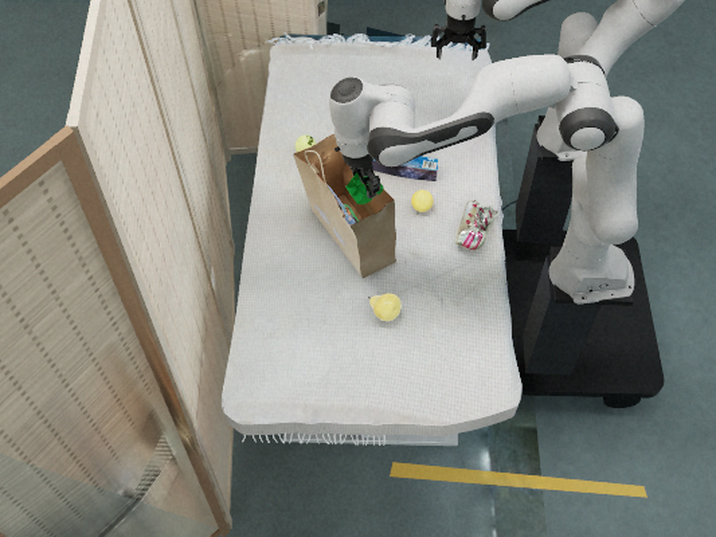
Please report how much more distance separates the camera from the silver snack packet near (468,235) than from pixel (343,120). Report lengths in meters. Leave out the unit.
0.53

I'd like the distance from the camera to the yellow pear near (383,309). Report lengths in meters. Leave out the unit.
2.11

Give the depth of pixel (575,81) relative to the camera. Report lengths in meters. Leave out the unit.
1.66

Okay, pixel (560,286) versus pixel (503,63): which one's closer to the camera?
pixel (503,63)

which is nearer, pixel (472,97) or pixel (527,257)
pixel (472,97)

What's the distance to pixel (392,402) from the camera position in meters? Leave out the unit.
2.04

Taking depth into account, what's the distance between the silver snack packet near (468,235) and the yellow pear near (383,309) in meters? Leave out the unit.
0.33

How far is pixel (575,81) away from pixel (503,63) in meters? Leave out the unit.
0.15

